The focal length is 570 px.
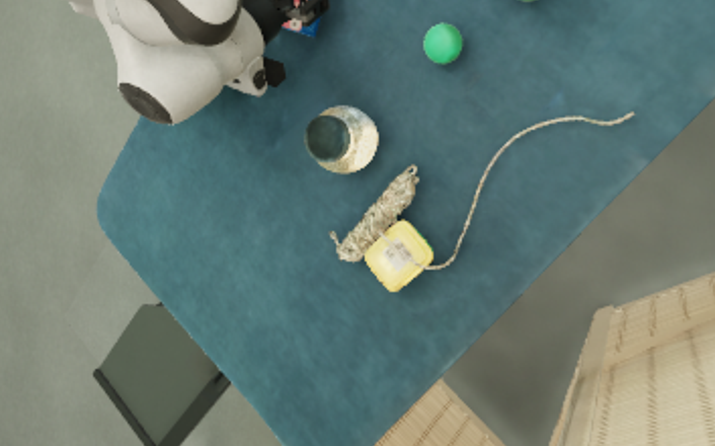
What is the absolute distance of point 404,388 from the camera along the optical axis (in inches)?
34.65

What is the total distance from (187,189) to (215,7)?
0.505 meters

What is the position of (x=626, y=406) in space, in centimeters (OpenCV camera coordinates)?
(37.2, 25.3, 77.3)

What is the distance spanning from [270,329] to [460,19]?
0.583 m

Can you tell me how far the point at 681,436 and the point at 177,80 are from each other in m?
0.699

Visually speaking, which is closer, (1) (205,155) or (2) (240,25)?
(2) (240,25)

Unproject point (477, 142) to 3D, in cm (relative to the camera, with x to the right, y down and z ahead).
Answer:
(16.7, -11.1, 78.9)

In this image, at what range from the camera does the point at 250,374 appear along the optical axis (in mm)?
1015

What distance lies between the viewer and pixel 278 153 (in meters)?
0.940

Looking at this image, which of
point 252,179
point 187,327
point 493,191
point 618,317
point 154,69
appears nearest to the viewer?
point 154,69

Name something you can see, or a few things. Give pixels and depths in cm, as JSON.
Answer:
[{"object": "clear jar", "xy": [363, 157], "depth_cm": 82.2}, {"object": "green ball", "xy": [448, 43], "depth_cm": 74.5}]

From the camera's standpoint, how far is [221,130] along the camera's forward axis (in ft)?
3.241

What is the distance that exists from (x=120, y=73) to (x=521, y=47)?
0.498 meters

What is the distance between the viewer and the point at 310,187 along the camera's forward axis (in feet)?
3.015

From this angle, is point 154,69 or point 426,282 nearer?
point 154,69

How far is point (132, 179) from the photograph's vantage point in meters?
1.095

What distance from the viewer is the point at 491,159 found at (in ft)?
2.566

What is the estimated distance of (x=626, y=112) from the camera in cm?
69.9
